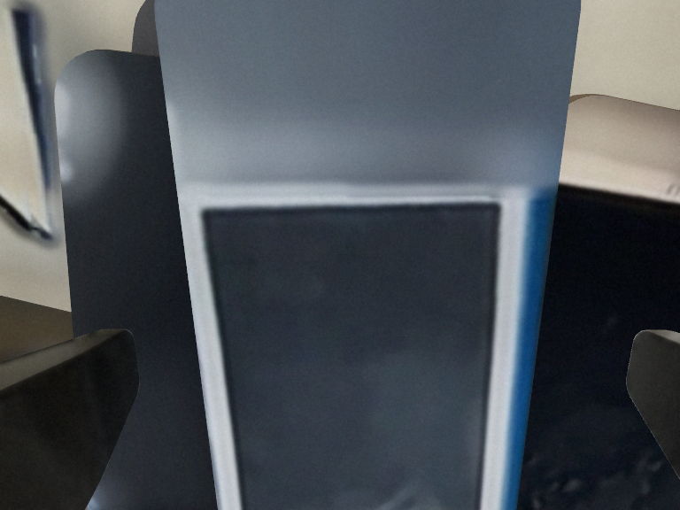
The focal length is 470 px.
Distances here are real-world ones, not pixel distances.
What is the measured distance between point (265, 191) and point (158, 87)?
0.027m

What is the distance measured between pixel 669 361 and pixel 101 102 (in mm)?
96

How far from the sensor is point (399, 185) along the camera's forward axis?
7.5 cm

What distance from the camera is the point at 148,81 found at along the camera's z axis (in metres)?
0.080

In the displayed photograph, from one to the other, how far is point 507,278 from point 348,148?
0.114 feet

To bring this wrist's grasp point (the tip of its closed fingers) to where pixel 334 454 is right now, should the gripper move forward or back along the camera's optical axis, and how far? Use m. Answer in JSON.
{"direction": "forward", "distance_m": 0.018}

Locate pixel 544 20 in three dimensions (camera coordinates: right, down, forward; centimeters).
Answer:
(2.9, -3.3, 6.7)

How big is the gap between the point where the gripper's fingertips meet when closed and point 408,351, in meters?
0.012

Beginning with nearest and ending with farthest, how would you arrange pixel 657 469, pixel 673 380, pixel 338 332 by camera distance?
1. pixel 673 380
2. pixel 338 332
3. pixel 657 469

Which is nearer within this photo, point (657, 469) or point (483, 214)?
point (483, 214)

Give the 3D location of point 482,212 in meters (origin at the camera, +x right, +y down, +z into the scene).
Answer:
(0.023, -0.007, 0.076)

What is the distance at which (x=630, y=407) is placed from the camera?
111mm

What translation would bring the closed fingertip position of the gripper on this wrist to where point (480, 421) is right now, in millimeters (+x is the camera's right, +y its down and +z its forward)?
(20, 15, 16)

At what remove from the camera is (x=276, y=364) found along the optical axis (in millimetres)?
85

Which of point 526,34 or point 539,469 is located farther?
point 539,469

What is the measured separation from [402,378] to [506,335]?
20 mm

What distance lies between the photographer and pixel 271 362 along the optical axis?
8.5 cm

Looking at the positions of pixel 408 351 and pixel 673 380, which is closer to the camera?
pixel 673 380

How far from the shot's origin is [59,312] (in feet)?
0.358

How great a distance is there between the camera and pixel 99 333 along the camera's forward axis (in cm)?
6.7

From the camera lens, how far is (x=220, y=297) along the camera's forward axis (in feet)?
0.265

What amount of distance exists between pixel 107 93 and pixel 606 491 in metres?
0.143

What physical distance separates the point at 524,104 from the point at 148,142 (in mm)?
63

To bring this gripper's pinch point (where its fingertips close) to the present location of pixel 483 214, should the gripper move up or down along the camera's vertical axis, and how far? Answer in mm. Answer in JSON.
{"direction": "up", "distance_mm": 23}

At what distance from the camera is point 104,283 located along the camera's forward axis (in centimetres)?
9.2

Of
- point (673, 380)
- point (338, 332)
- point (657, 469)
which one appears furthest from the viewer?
point (657, 469)

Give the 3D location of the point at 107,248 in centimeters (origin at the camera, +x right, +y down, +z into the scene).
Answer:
(-4.4, -0.1, 9.0)
